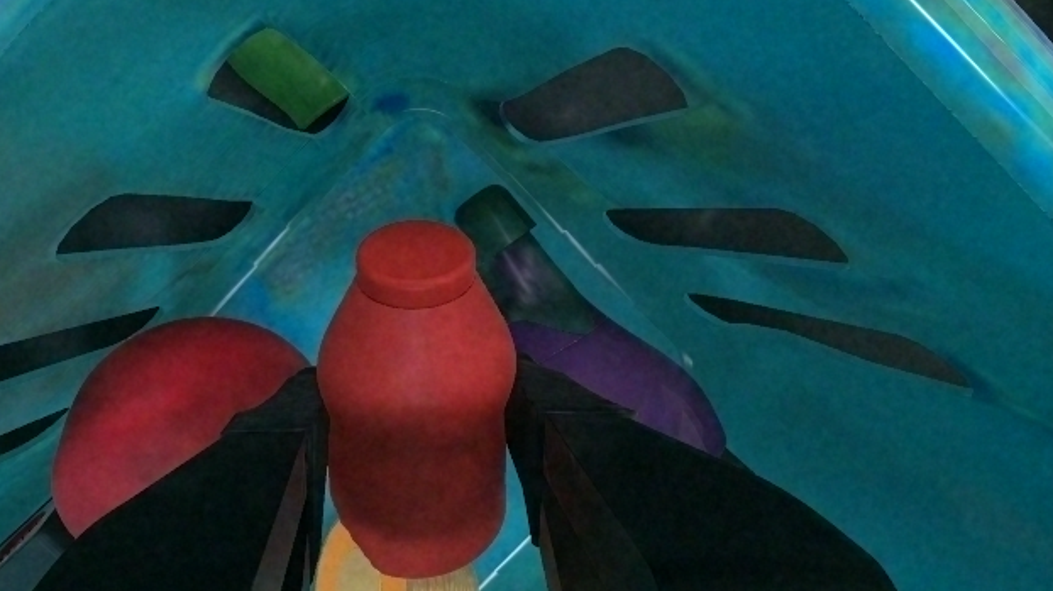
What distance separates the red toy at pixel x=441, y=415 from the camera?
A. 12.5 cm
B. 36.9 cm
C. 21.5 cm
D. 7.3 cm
A
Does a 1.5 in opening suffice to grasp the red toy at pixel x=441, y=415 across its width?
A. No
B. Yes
B
